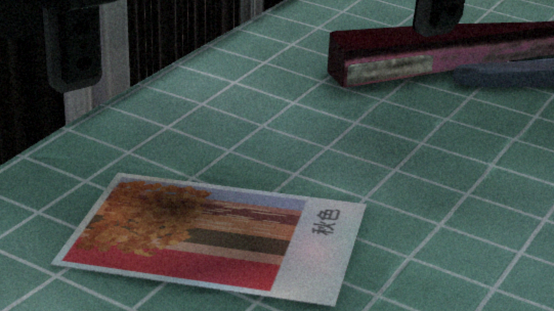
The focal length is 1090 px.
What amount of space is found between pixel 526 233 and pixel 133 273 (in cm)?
21.3

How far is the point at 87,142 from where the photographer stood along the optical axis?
0.652m

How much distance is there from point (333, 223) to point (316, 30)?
0.867 feet

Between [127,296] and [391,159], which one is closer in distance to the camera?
[127,296]

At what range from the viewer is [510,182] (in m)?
0.635

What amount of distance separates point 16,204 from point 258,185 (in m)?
0.134

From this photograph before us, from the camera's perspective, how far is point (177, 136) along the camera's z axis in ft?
2.180

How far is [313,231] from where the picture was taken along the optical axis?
576 millimetres

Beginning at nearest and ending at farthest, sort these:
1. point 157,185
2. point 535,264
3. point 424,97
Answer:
1. point 535,264
2. point 157,185
3. point 424,97

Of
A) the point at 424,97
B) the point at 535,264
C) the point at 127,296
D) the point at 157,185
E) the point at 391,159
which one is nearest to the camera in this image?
the point at 127,296

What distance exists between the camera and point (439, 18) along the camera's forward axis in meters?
0.503

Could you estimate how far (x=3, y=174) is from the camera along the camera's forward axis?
2.031 feet

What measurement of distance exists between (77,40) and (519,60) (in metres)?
0.433

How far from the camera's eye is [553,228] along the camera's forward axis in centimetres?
59.5

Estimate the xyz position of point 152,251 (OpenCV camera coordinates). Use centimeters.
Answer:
(-6.4, 4.9, 55.6)

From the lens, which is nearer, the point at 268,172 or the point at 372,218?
the point at 372,218

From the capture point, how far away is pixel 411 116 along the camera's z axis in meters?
0.702

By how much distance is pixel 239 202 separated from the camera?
1.963ft

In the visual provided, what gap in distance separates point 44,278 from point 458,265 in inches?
8.22

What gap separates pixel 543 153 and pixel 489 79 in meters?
0.093

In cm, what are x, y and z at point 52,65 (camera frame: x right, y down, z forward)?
(-9.0, -3.6, 44.2)

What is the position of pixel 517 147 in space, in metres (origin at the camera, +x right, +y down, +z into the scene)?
(0.148, -0.005, 0.670)

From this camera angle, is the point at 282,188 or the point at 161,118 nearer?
the point at 282,188
